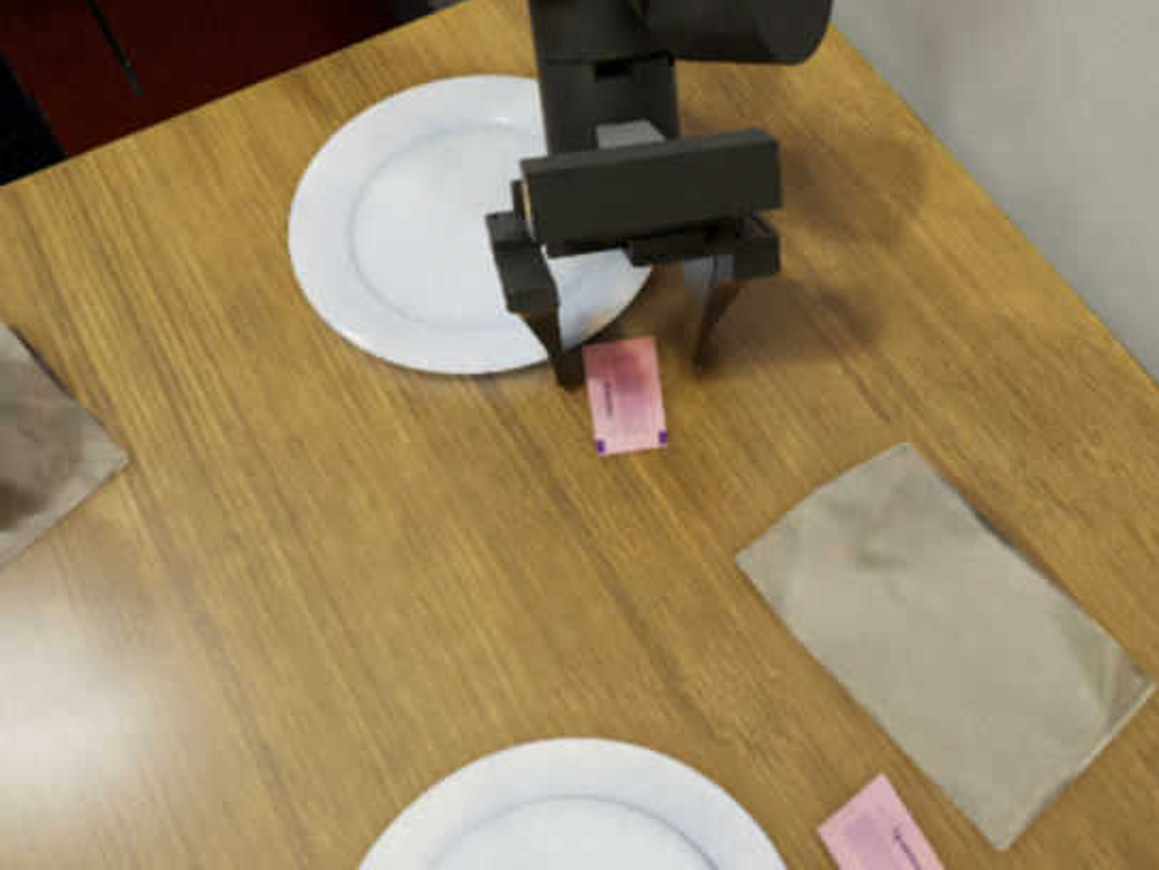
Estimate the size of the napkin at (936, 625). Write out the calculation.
True size ≈ 16.2 cm
Edge pixels: (807, 496), (1081, 770)
Size in the image = sqrt((1081 - 807)^2 + (770 - 496)^2) = 387 px
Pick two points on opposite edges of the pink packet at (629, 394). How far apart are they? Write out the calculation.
True size ≈ 3.4 cm
Edge pixels: (590, 401), (660, 390)
Size in the image = sqrt((660 - 590)^2 + (401 - 390)^2) = 71 px
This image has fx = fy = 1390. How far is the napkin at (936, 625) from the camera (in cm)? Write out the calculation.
Depth = focal length * true size / size in the image = 1390 * 16.2 / 387 = 58.2 cm
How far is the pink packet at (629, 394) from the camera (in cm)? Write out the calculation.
Depth = focal length * true size / size in the image = 1390 * 3.4 / 71 = 66.6 cm
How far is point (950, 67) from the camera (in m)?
0.753
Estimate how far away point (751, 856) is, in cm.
54.9
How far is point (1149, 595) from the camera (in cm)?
61.2
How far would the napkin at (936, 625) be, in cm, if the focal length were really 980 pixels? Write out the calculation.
Depth = focal length * true size / size in the image = 980 * 16.2 / 387 = 41.0 cm
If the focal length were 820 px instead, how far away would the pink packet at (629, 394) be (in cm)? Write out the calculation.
Depth = focal length * true size / size in the image = 820 * 3.4 / 71 = 39.3 cm
